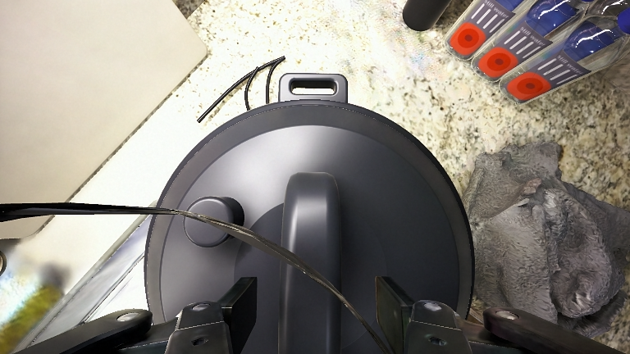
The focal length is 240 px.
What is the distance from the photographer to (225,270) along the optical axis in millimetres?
158

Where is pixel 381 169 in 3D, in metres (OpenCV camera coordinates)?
(0.047, -0.006, 0.172)

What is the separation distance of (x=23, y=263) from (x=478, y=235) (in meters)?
0.733

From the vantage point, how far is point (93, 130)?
0.362 metres

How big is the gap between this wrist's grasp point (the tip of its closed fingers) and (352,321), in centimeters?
5.2

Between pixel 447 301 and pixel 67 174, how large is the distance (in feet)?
1.728

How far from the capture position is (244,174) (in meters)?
0.169

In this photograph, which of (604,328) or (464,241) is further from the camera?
(604,328)

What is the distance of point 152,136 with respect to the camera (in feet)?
1.375

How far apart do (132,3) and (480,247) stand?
58.3cm

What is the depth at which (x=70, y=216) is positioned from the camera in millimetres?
404

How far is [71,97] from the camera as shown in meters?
0.314

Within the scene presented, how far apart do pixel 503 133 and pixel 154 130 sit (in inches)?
24.22

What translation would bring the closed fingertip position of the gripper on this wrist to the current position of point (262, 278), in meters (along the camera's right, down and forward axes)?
(-0.034, 0.006, 0.034)

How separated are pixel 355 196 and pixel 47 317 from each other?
1.846 ft

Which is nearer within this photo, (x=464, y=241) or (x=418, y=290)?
(x=418, y=290)

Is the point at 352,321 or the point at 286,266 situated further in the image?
the point at 352,321

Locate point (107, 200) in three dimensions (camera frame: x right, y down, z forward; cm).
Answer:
(-35.2, 4.0, 40.7)

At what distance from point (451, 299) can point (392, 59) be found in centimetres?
40.8

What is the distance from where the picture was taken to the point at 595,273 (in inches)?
12.07

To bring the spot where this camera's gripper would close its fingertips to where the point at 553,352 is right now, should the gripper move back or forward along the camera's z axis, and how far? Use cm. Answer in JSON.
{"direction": "back", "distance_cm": 6.8}

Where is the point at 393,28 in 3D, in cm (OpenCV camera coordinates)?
(14.5, -27.6, 44.6)

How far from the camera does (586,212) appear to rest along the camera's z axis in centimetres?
33.3

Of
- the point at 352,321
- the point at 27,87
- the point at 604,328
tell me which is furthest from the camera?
the point at 604,328

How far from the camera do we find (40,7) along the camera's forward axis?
0.802 feet

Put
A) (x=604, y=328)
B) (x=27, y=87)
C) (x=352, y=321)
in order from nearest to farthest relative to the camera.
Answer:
(x=352, y=321) → (x=27, y=87) → (x=604, y=328)

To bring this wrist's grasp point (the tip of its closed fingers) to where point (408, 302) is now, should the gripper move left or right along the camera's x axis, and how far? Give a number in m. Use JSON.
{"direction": "right", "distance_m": 0.032}
